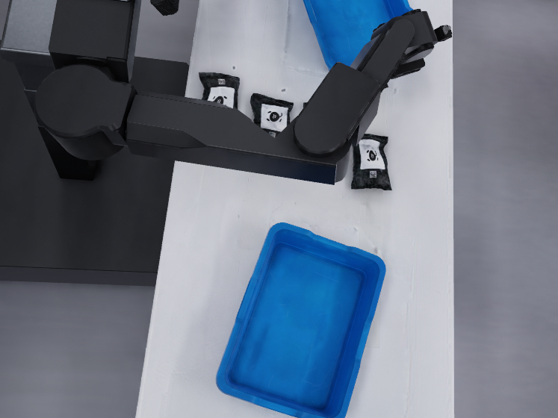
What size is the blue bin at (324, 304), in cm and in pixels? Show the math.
Actual size ~ 31.9 cm
Edge pixels: (275, 411), (332, 240)
Size in pixels = sqrt((332 - 275)**2 + (411 - 240)**2) = 180 px
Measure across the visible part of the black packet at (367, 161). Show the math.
Actual size ~ 7.5 cm
Edge pixels: (352, 161), (387, 162)
Size in pixels = sqrt((387 - 352)**2 + (162 - 161)**2) = 35 px
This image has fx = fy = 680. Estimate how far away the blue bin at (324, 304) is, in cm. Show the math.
Distance from the camera = focal length * actual size / size in pixels = 680 * 31.9 / 180 = 120.5 cm
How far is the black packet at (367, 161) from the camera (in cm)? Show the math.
Distance from the camera = focal length * actual size / size in pixels = 680 * 7.5 / 35 = 145.7 cm
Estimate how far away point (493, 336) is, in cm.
218.8
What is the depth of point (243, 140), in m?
1.023
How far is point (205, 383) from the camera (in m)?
1.216
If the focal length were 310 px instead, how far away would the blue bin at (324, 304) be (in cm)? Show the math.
Distance from the camera = focal length * actual size / size in pixels = 310 * 31.9 / 180 = 54.9 cm
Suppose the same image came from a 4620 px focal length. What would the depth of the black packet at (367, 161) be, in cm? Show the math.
Distance from the camera = focal length * actual size / size in pixels = 4620 * 7.5 / 35 = 990.0 cm
